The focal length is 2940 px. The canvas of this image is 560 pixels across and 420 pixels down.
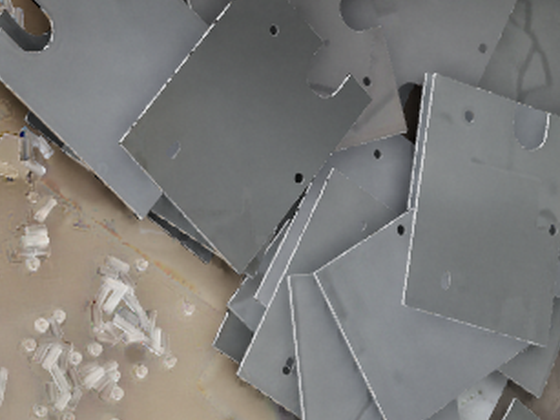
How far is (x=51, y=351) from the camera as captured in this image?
2.873ft

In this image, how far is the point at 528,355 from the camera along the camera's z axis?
965 millimetres

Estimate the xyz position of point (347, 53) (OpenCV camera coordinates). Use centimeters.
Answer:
(2.1, -4.9, 93.4)

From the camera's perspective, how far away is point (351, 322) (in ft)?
3.018

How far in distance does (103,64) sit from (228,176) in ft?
0.175

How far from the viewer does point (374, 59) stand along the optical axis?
94.0 cm

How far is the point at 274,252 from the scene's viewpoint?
0.920 metres

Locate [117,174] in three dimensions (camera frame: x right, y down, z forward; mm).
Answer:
(-49, -11, 884)

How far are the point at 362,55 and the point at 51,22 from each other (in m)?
0.112

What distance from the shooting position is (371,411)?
3.038 ft

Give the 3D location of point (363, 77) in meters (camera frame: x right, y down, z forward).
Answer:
(0.027, -0.042, 0.937)

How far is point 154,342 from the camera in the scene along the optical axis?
35.23 inches

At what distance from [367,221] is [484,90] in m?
0.062

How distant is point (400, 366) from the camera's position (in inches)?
36.56

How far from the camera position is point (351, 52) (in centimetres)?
93.5
